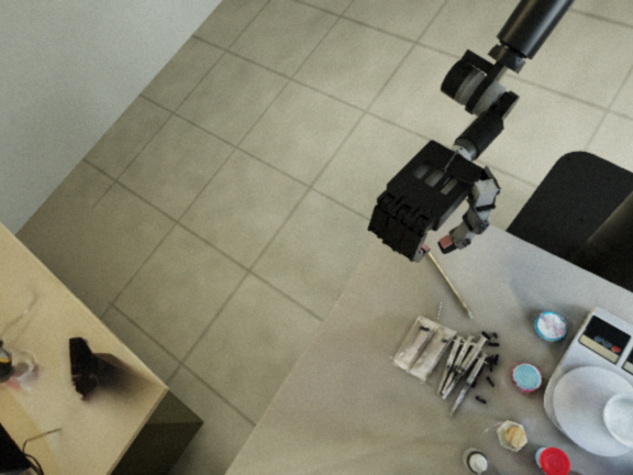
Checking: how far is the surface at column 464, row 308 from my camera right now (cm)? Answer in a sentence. Measured from the camera, the surface at column 464, row 308 is 84.6 centimetres away.
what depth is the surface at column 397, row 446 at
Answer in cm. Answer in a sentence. The picture puts the surface at column 397, row 446 at a depth of 79.0 centimetres.
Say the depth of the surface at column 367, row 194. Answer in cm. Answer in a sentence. Relative to the camera, the surface at column 367, row 194 sits at a depth of 184.7 centimetres.
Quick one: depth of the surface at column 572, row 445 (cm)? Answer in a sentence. The surface at column 572, row 445 is at a depth of 72.5 centimetres.
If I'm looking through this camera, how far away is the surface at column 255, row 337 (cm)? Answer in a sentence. From the lens, the surface at column 255, row 337 is about 173.1 centimetres away.
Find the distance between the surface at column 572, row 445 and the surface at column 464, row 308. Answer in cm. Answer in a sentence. As the crow flies, the surface at column 572, row 445 to the surface at column 464, row 308 is 28.8 centimetres.
